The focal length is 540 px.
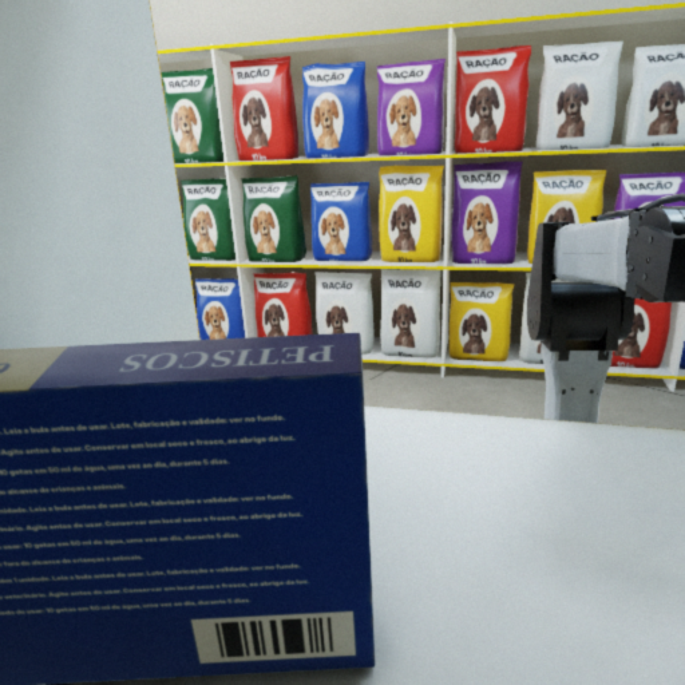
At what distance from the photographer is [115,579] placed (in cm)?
15.4

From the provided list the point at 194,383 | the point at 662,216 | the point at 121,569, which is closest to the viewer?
the point at 194,383

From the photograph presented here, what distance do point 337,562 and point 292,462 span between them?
3.6 cm

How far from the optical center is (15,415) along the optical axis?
0.133m

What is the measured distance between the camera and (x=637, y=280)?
0.334 metres

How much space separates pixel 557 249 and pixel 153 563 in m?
0.483

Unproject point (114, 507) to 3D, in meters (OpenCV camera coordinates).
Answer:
(-0.060, 0.044, 0.144)

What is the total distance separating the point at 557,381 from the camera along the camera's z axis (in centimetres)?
57.5

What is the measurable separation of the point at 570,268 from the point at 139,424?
463mm

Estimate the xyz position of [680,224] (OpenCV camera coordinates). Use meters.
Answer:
(0.189, -0.066, 0.304)

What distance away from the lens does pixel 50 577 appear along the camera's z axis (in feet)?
0.501

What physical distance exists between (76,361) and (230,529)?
6.0cm

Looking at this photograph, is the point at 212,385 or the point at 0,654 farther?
the point at 0,654

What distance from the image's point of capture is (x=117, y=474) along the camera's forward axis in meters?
0.140

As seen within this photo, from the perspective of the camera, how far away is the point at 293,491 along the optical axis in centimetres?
14.3

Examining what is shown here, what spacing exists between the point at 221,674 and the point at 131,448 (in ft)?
0.276

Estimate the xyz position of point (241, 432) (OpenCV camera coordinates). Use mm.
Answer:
(-25, 23, 136)

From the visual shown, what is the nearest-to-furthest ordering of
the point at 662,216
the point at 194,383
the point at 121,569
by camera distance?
1. the point at 194,383
2. the point at 121,569
3. the point at 662,216

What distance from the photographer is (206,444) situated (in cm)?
13.7

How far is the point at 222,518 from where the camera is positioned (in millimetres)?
146

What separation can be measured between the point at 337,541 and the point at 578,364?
1.580 feet

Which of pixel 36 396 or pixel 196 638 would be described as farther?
pixel 196 638

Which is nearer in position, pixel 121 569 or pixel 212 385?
pixel 212 385
